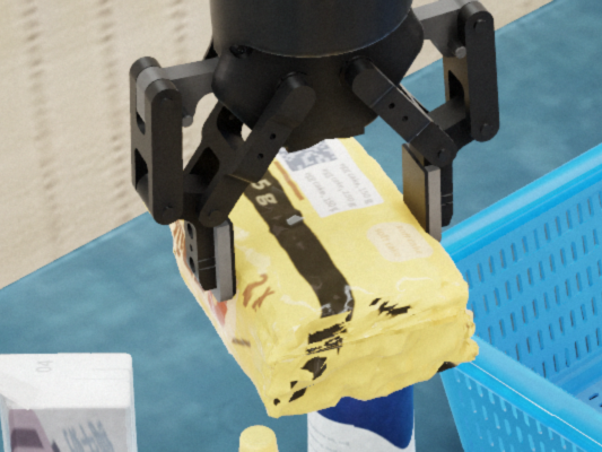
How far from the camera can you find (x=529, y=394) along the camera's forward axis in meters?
1.294

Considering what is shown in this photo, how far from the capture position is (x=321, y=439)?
4.244ft

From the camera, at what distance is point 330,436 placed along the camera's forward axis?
1.288 meters

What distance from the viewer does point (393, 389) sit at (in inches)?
44.57

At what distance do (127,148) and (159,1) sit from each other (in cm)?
12.3

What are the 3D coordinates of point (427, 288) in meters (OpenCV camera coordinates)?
(0.048, 0.024, 1.109)

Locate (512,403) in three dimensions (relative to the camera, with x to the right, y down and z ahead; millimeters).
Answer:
(94, 79, 1298)

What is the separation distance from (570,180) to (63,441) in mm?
294

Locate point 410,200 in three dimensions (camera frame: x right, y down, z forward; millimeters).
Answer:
(43, -10, 1149)

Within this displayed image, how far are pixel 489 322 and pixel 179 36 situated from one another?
2.735 ft

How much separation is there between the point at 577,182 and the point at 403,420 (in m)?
0.199

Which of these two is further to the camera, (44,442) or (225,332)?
(44,442)

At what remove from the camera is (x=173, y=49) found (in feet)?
7.238

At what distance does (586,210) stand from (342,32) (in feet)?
1.391

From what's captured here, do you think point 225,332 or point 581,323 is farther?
point 581,323

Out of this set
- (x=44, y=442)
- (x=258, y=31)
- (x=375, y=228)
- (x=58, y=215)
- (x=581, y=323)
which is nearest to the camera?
(x=258, y=31)

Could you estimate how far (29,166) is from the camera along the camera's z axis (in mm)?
2185

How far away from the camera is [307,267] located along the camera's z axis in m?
1.117

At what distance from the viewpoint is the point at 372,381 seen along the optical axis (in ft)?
3.683

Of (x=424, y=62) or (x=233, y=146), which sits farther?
(x=424, y=62)

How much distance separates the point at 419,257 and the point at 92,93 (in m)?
1.087

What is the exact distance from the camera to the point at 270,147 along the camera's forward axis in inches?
42.61

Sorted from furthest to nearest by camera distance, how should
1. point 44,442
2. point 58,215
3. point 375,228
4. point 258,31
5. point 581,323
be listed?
point 58,215 > point 581,323 > point 44,442 > point 375,228 > point 258,31
